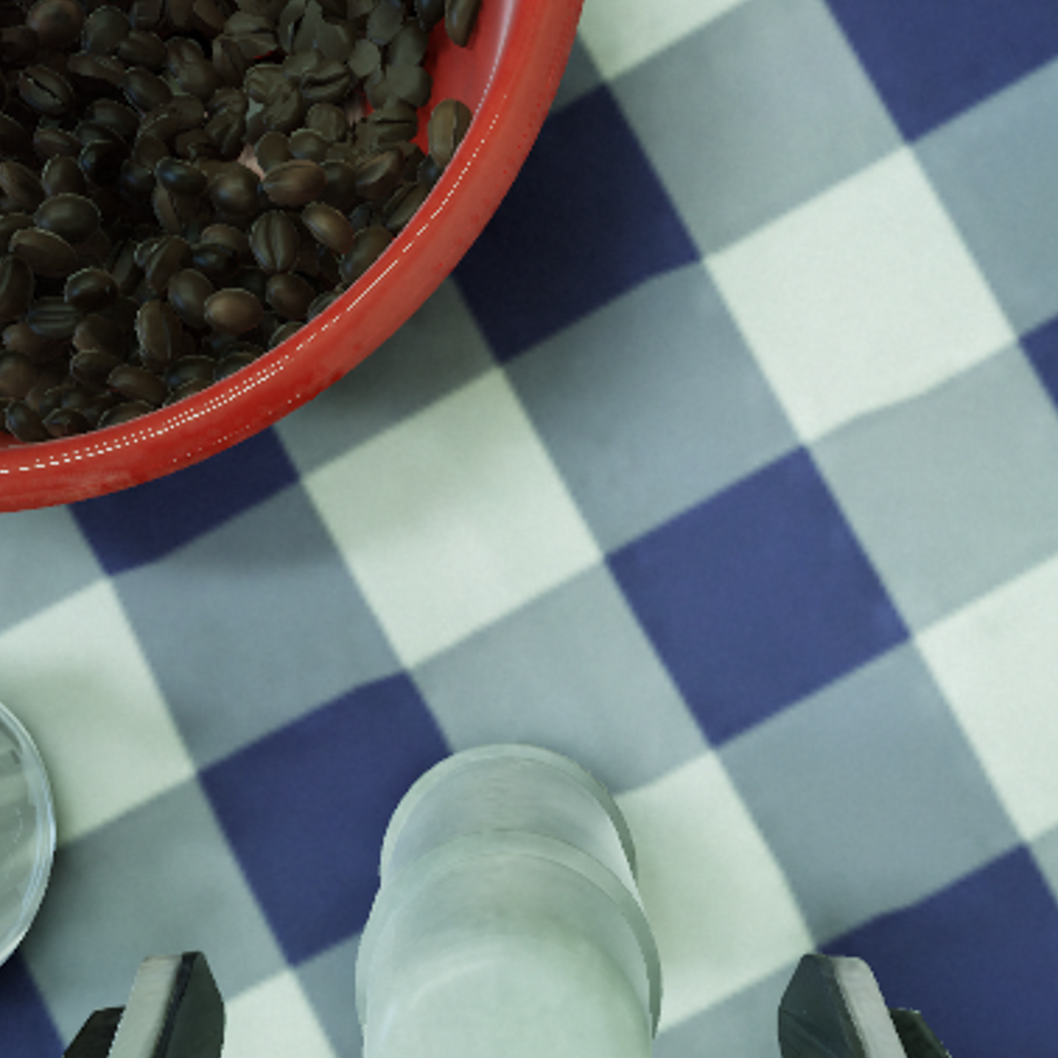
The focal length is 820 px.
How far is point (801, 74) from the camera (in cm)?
15.5
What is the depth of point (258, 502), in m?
0.16
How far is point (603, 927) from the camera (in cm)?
8.9
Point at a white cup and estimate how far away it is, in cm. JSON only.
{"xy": [510, 975], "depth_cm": 8.1}
